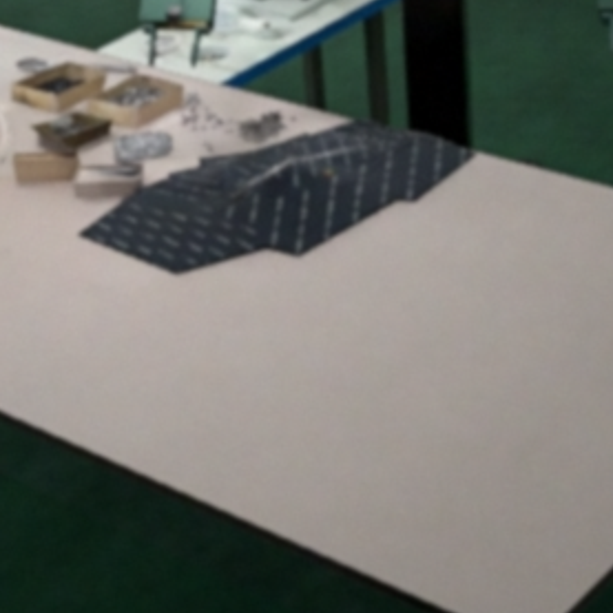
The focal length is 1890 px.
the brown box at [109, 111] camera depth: 416 cm
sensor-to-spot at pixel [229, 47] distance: 454 cm
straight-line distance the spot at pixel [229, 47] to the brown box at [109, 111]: 49 cm
